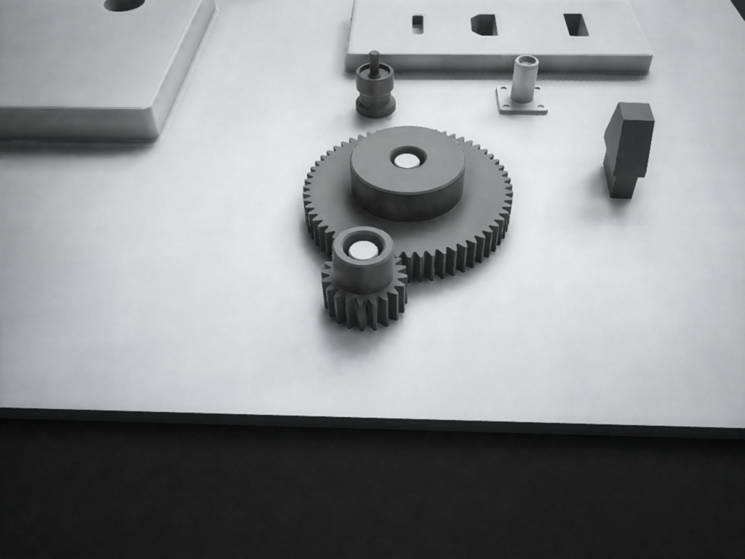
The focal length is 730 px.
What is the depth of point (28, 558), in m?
0.156
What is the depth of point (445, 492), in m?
0.165
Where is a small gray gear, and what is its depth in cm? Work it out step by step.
Position in the image: (377, 287)
Edges: (364, 226), (364, 330)
Span in pixels = 330 - 226 = 104 px
Actual span ≈ 2.7 cm
Depth = focal length × actual span / span in pixels = 730 × 2.7 / 104 = 19.0 cm
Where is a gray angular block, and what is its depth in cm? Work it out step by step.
Position in the image: (631, 161)
Edges: (617, 198), (633, 102)
Span in pixels = √((633 - 617)² + (198 - 102)²) = 97 px
Actual span ≈ 2.9 cm
Depth = focal length × actual span / span in pixels = 730 × 2.9 / 97 = 21.8 cm
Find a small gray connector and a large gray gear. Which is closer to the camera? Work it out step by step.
Small gray connector: at (372, 107), depth ≈ 26.1 cm
Large gray gear: at (465, 180), depth ≈ 22.0 cm
Compare the depths: 22.0 < 26.1
Closer to the camera: large gray gear
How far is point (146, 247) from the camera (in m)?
0.216
